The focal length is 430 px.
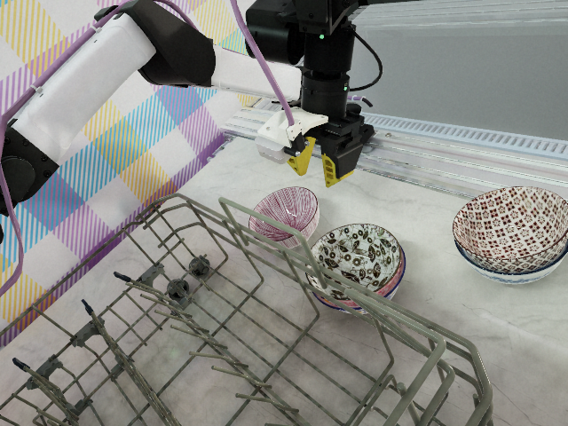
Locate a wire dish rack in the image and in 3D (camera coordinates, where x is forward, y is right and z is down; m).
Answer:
[201, 265], at (0.670, -0.129, 0.083)

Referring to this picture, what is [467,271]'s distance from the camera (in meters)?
0.527

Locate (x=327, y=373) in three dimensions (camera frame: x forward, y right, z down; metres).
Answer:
(0.503, 0.051, 0.189)

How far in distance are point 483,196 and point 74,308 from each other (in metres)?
0.698

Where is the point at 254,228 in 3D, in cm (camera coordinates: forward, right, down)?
(66.0, -4.6, 2.4)

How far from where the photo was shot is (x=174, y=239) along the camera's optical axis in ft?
2.639

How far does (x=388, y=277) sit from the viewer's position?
523 mm

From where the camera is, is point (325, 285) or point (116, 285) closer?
point (325, 285)

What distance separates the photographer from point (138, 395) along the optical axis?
584mm

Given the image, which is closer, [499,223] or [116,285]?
[499,223]

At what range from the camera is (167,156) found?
3.224 ft

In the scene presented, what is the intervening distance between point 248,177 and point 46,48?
43.1 cm

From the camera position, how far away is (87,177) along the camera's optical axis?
2.868ft

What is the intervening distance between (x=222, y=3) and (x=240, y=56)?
442 mm

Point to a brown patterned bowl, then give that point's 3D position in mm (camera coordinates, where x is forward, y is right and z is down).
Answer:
[491, 231], at (514, 250, 22)

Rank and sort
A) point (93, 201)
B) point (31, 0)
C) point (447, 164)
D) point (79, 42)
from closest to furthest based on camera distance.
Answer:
point (79, 42), point (447, 164), point (31, 0), point (93, 201)

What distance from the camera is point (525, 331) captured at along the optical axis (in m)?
0.451

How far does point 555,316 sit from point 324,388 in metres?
0.261

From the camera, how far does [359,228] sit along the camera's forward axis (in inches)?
21.71
